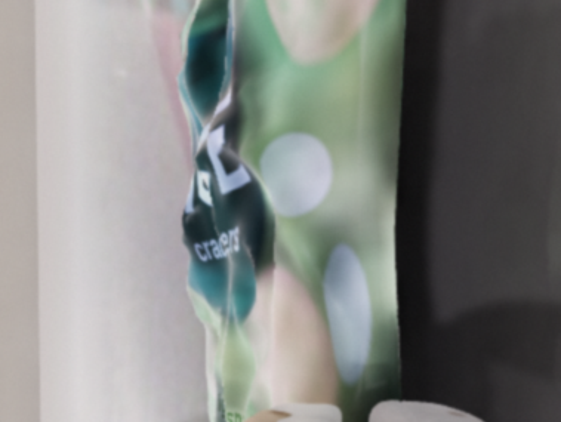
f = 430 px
Prompt: Okay, pixel [203, 94] versus pixel [546, 0]: which one's closer to the camera?
Response: pixel [546, 0]

Prompt: Out of pixel [268, 108] and pixel [265, 248], which is closer in?
Response: pixel [268, 108]

Prompt: depth of pixel [427, 348]
Response: 4.8 inches

Prompt: For this image, determine the depth of pixel [523, 206].
Response: 4.0 inches

Prompt: Find the distance between pixel [409, 96] and the camera.
Response: 5.0 inches

Prompt: How far is pixel [427, 348] away from pixel [268, 108]?
Response: 3.2 inches

Prompt: What's the 3D distance pixel [409, 96] to pixel [523, 206]?
Response: 1.8 inches

